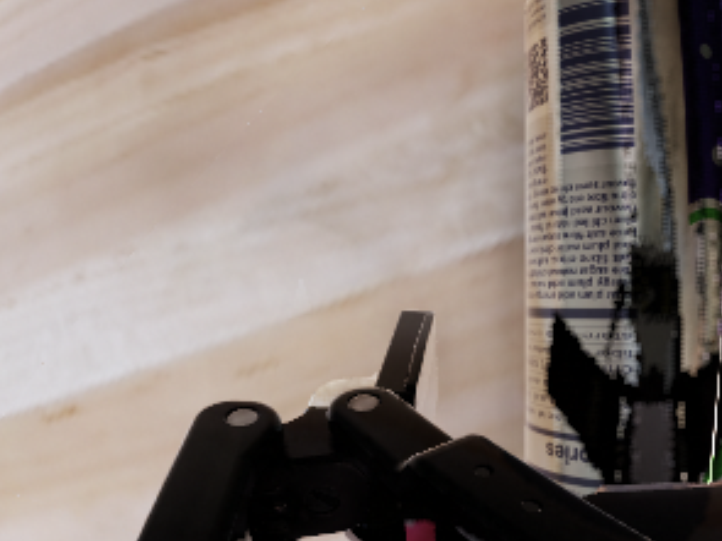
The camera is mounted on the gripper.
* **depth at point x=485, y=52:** 19cm.
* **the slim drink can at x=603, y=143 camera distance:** 13cm.
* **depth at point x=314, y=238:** 20cm.
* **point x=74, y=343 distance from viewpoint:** 21cm.
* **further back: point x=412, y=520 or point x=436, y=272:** Point x=436, y=272.
